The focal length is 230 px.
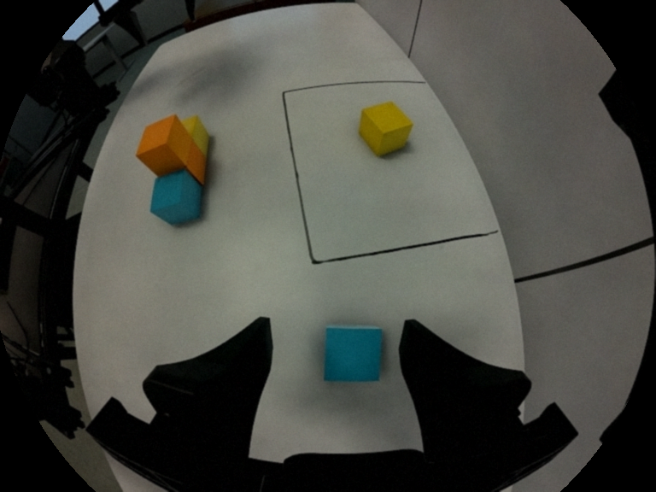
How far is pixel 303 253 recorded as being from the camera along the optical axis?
213mm

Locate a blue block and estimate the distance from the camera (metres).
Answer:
(172, 196), 0.187 metres

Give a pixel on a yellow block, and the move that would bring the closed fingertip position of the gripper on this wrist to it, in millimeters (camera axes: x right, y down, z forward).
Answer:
(200, 138), offset (-156, -173, 111)

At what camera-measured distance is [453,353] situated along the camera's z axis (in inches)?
2.93

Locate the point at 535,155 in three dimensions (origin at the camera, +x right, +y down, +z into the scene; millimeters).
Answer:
(191, -83, 142)

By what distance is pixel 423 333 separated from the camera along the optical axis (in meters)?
0.092

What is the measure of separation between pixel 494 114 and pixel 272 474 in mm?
299

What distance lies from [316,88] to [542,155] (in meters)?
0.288

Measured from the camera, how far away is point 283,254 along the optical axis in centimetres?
21.3

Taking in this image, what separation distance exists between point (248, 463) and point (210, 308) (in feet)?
0.587

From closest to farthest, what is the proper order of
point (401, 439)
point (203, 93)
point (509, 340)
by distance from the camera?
point (401, 439), point (509, 340), point (203, 93)

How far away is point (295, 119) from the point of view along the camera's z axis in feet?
0.848

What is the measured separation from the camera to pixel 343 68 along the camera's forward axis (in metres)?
0.291

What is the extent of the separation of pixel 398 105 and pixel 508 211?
19.6 cm

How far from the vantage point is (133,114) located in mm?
286

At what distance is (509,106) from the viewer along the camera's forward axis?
152 mm

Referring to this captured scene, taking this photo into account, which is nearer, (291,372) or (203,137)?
(291,372)

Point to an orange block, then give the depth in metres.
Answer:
[170, 136], 0.163 metres

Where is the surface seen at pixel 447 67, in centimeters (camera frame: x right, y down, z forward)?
(16.3, -24.3, 22.4)

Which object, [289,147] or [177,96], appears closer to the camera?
[289,147]
